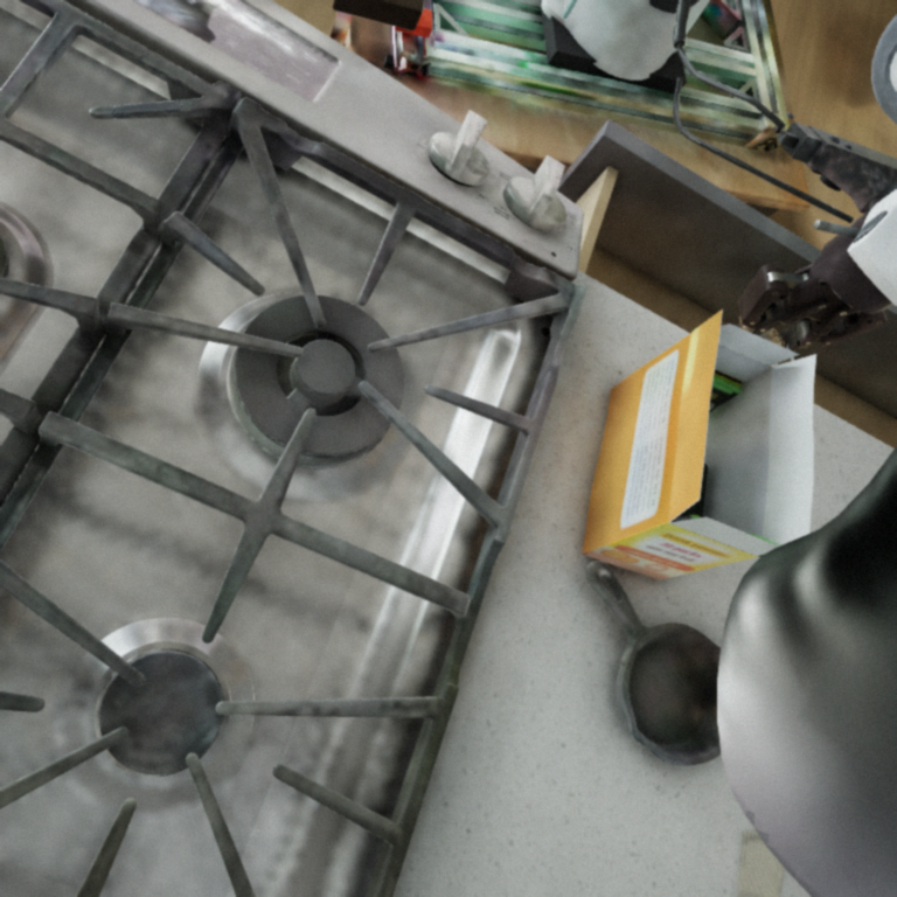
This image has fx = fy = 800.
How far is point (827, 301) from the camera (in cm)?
70.0
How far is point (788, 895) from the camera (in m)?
0.562
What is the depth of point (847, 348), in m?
0.929
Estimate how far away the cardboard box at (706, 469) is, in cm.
53.8
